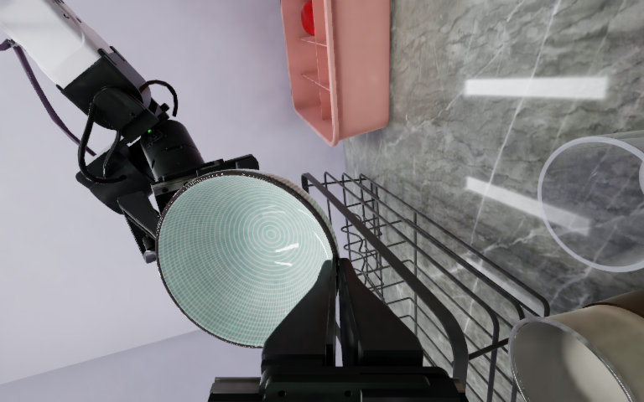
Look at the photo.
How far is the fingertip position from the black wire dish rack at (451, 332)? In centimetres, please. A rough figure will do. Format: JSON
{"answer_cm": 8}
